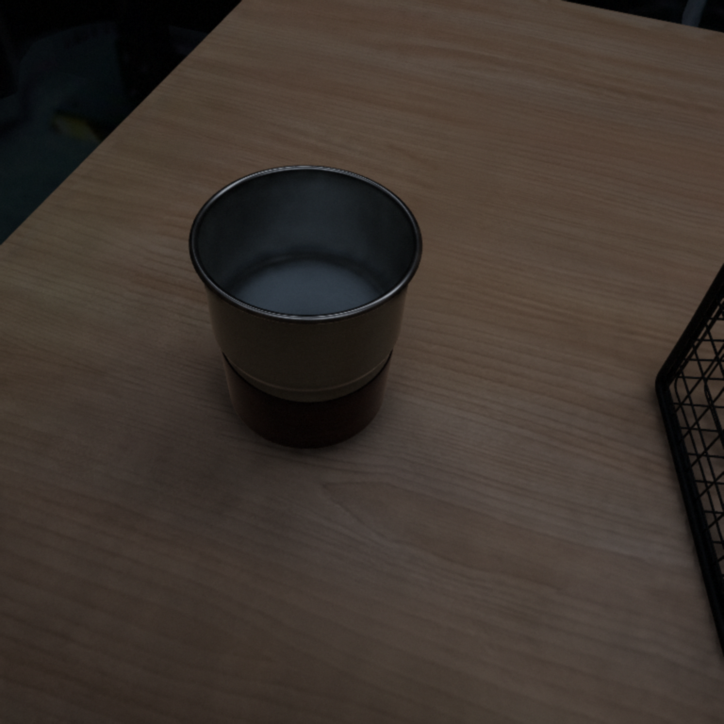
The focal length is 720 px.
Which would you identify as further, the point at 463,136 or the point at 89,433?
the point at 463,136

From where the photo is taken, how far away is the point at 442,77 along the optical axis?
0.471m

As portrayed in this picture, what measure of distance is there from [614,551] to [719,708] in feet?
0.191

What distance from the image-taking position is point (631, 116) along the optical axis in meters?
0.454

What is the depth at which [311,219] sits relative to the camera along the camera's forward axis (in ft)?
0.924

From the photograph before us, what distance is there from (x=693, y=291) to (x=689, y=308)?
1.3cm

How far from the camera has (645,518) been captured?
27.6 cm

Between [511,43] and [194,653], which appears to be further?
[511,43]

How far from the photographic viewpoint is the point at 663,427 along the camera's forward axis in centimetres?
30.3

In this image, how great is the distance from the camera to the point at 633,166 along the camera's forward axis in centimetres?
42.0

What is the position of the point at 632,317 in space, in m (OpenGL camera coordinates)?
(0.129, 0.021, -0.343)

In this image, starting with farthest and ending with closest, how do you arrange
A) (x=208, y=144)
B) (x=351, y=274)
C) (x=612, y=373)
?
(x=208, y=144) → (x=612, y=373) → (x=351, y=274)

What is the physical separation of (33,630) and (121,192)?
229 mm

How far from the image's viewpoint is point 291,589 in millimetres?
251

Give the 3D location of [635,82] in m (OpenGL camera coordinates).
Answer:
(0.183, 0.187, -0.481)

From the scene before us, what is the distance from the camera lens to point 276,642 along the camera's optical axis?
0.239 m

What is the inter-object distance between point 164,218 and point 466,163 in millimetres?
172

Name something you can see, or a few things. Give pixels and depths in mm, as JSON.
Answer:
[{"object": "black wire basket", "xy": [711, 586], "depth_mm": 256}, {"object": "cream metal cup", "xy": [270, 238], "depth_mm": 285}]
